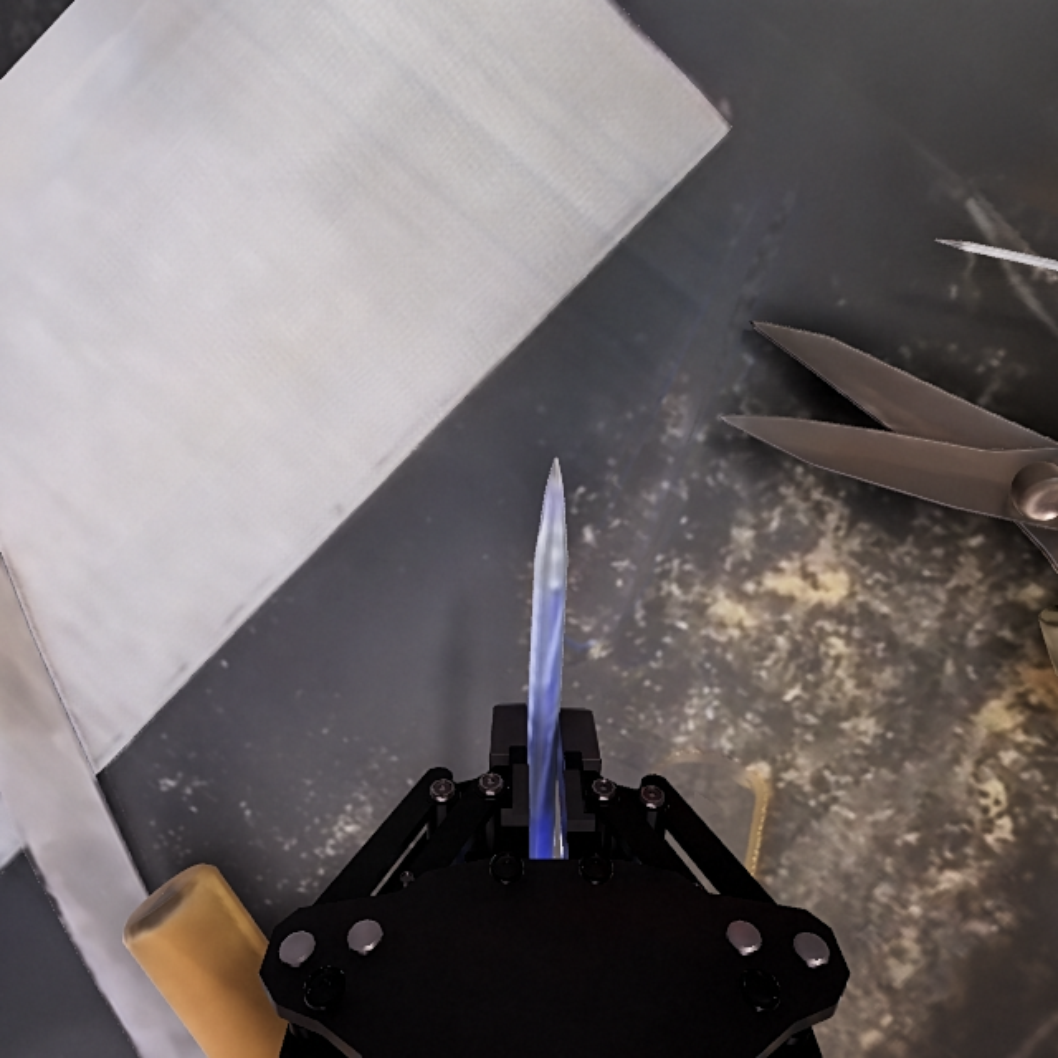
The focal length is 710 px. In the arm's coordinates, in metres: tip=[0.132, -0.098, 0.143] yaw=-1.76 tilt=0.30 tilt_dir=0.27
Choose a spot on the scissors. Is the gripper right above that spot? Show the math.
Scissors: at (1009, 467)
Spot straight below the gripper: (555, 655)
Gap right in the image ≈ 0.115 m
Gap up in the image ≈ 0.069 m
Image right, in the arm's axes = (cos(yaw), sin(yaw)) = (cos(-1.76), sin(-1.76)) = (-0.188, -0.982)
Image up, in the arm's axes = (-sin(yaw), cos(yaw)) = (0.982, -0.188)
Move = gap right · image right + gap up · image up = 0.115 · (-0.188, -0.982) + 0.069 · (0.982, -0.188) = (0.046, -0.126) m
Target = tip + move = (0.132, -0.098) + (0.046, -0.126) = (0.178, -0.224) m
Distance to move = √(0.046² + (-0.126)²) = 0.134 m
Lined up (within 0.02 m)? 0.134 ≥ 0.02, so no
